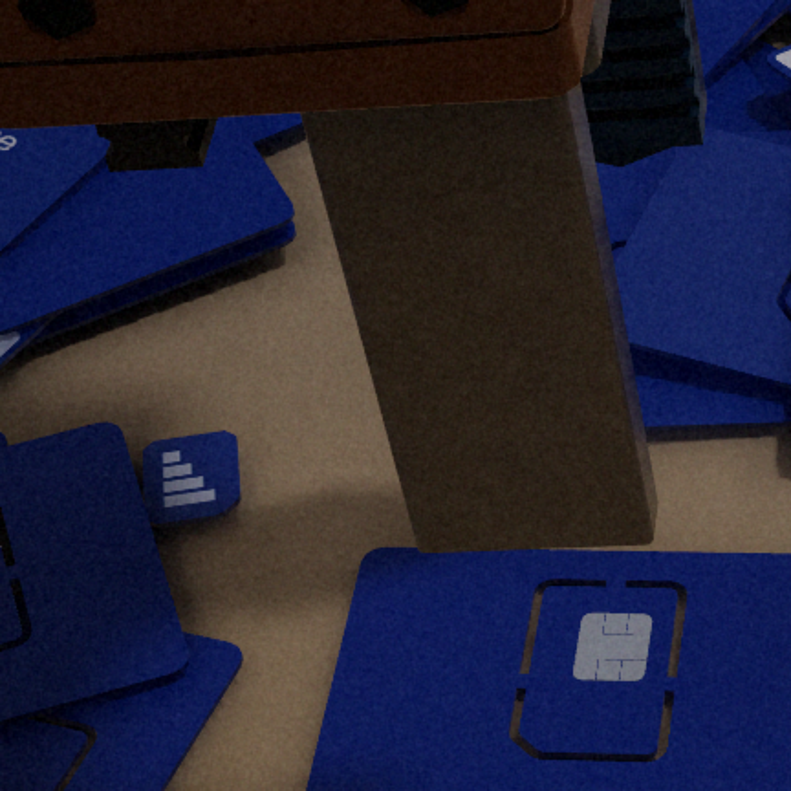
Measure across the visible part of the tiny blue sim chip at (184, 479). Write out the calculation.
Actual span ≈ 1.2 cm
Edges: (142, 486), (239, 472)
Span in pixels = √((239 - 142)² + (486 - 472)²) = 98 px
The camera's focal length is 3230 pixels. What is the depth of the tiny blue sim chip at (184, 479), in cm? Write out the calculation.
Distance = focal length · actual span / span in pixels = 3230 · 1.2 / 98 = 39.6 cm
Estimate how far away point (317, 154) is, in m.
0.283
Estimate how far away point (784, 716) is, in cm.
35.8
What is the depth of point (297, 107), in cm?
22.7
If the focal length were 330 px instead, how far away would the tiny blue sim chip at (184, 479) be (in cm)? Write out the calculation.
Distance = focal length · actual span / span in pixels = 330 · 1.2 / 98 = 4.0 cm
